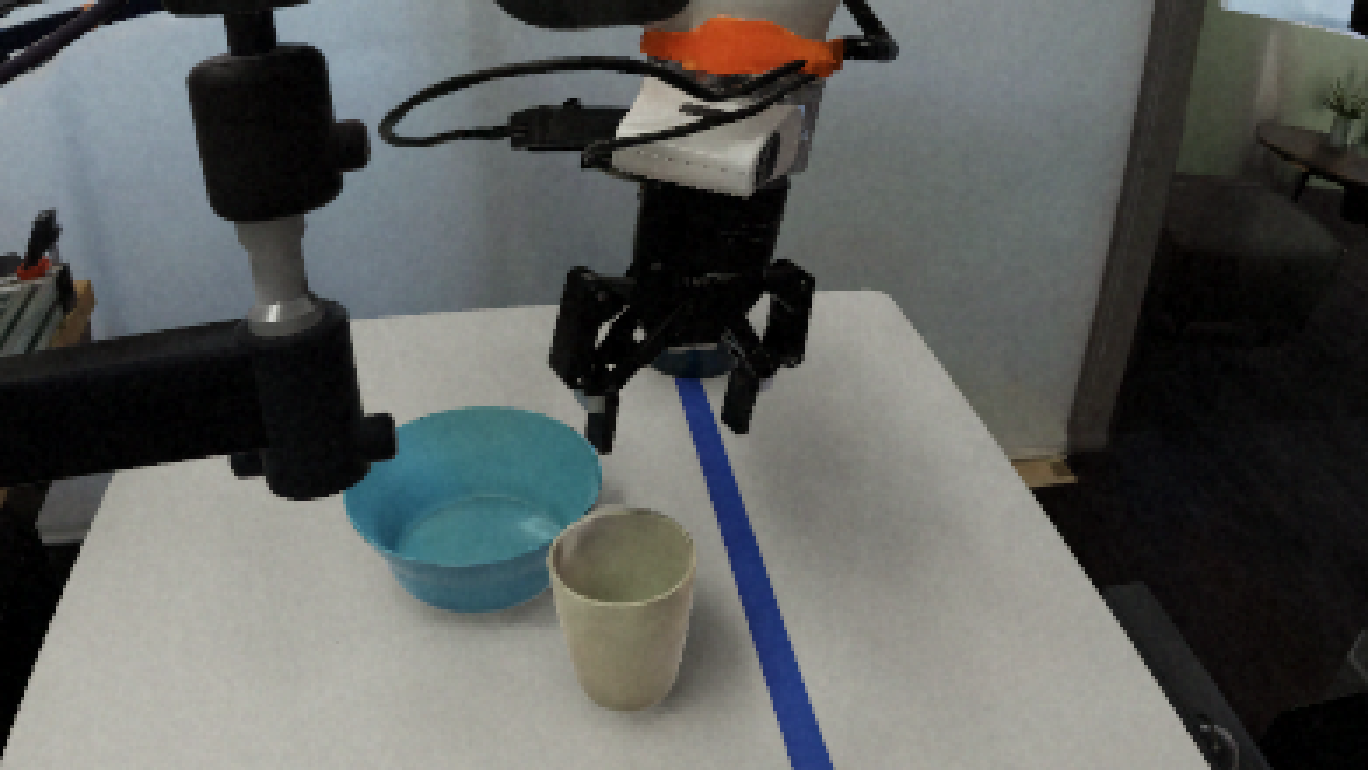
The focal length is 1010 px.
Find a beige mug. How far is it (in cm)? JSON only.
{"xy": [628, 575], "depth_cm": 61.0}
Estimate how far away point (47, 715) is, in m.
0.55
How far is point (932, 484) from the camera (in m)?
0.79
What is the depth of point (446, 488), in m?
0.74
